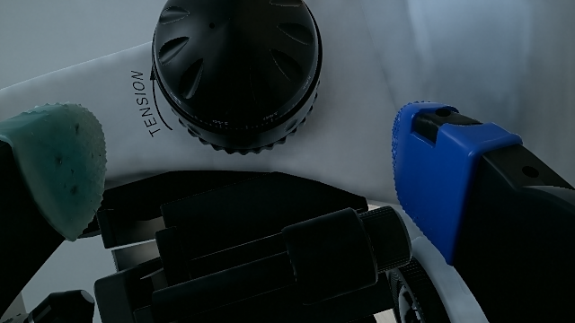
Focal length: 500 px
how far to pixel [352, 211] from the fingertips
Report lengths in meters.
0.051 metres
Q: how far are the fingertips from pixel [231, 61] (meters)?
0.017 metres
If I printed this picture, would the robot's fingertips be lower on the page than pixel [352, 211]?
no
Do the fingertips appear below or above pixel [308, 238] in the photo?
above
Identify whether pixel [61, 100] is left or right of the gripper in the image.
left
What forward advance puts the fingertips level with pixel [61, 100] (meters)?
0.066 metres
